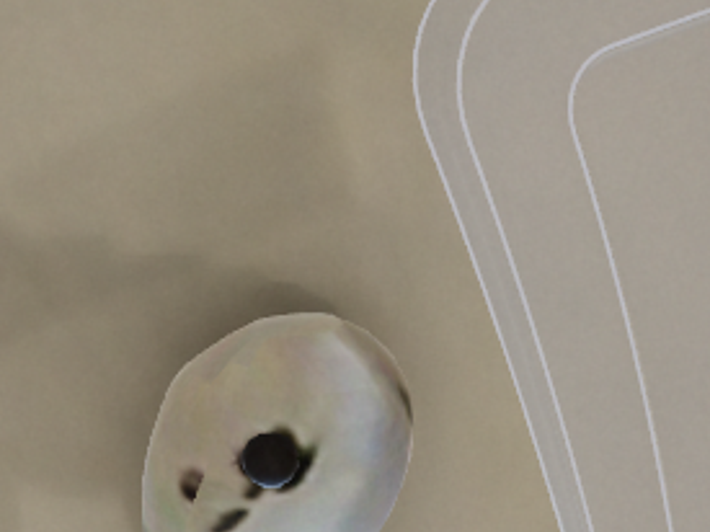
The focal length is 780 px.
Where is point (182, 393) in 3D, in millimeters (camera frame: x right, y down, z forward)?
(-37, 27, 163)

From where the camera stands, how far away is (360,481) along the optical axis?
0.16 meters

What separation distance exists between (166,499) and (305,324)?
0.163ft

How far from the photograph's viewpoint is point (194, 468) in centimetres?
15.5

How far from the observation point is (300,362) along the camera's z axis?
0.16m

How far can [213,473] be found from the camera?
0.15 meters

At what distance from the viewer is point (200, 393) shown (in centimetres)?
15.9

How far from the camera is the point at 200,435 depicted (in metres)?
0.15

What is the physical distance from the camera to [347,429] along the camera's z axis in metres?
0.15

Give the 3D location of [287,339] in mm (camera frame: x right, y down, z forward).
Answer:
(-14, 15, 163)

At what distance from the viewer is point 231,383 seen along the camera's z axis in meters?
0.16

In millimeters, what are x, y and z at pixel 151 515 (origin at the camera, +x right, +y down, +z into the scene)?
(-46, 57, 168)

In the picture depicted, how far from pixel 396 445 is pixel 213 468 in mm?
39

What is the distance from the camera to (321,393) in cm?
15.4
